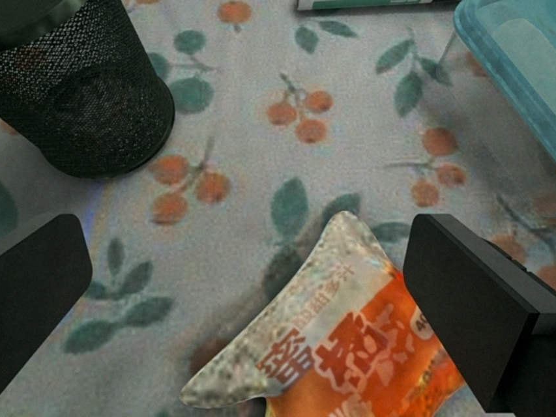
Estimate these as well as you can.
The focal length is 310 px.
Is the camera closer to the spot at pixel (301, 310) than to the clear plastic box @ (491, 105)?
Yes
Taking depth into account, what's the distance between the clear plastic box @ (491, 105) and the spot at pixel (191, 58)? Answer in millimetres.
193mm
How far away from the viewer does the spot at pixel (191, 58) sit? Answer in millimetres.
220mm
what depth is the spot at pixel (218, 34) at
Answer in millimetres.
228mm
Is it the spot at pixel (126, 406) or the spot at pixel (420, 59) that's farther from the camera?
The spot at pixel (420, 59)
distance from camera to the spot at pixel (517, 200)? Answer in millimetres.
194mm
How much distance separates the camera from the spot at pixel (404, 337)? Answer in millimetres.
142mm
